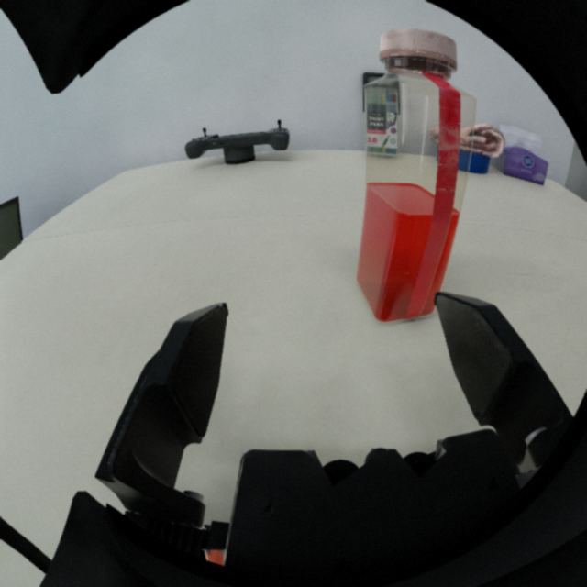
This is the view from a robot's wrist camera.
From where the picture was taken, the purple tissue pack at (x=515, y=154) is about 464mm away.
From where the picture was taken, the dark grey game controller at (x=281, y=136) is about 484mm away.
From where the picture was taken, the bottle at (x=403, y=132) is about 106mm away.
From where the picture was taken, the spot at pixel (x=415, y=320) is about 177mm away.
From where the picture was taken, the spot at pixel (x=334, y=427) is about 126mm away.
